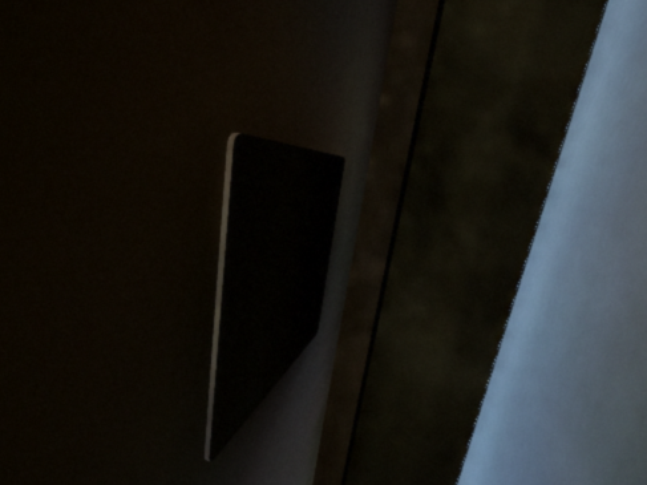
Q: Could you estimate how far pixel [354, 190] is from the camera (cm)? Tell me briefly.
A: Roughly 24.4 centimeters from the viewpoint.
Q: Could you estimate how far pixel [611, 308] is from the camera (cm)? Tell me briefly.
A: Somewhere near 14.6 centimeters.
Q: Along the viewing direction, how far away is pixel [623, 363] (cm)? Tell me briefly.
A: About 12.9 centimeters.
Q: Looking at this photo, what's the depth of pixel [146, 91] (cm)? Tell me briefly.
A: That's 6.8 centimeters.
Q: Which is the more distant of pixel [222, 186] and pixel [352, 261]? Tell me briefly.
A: Pixel [352, 261], I'd say.
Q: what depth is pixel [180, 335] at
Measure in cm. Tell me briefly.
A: Estimated at 9.3 centimeters.
